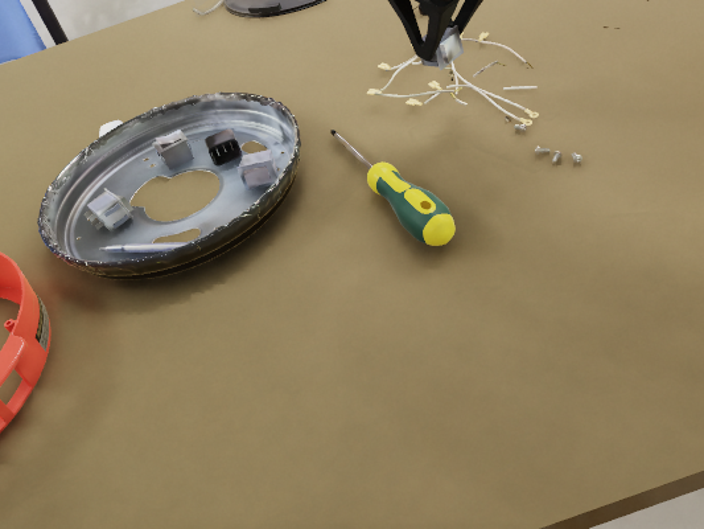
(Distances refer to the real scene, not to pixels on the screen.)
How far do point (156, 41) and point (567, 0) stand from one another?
1.708 ft

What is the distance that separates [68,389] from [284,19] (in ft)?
1.825

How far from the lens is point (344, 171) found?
0.581m

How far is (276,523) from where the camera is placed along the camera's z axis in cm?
36.4

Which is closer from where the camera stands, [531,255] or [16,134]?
[531,255]

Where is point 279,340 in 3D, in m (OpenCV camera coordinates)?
(-0.050, 0.052, 0.458)

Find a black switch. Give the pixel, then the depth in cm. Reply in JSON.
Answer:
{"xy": [230, 151], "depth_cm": 64.0}

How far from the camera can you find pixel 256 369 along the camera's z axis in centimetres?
44.4

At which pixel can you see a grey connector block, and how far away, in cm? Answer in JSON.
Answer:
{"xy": [452, 35], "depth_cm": 54.8}

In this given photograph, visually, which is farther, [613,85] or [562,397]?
[613,85]

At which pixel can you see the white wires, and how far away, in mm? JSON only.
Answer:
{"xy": [531, 114], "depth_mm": 572}

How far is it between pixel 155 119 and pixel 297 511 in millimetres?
456

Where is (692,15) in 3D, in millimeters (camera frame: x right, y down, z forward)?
(314, -230, 627)

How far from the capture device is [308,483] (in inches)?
14.81

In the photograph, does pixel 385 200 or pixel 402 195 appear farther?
pixel 385 200

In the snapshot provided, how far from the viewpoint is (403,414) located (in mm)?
394

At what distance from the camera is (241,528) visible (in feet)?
1.202

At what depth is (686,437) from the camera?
0.346 metres

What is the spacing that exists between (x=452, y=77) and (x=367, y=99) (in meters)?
0.083

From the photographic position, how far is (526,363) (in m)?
0.400
